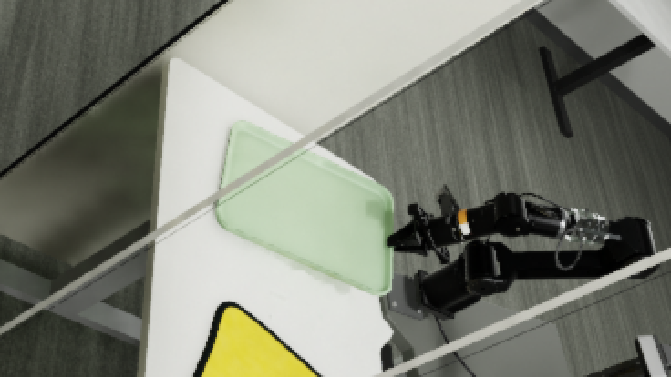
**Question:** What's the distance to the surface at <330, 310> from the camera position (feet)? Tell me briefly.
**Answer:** Depth: 6.1ft.

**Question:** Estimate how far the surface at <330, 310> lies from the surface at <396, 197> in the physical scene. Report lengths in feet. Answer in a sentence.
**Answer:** My estimate is 6.3ft.

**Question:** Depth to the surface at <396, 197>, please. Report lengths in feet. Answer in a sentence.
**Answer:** The surface at <396, 197> sits about 12.3ft away.

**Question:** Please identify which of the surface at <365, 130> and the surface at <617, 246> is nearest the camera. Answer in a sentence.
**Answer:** I'd say the surface at <617, 246>.

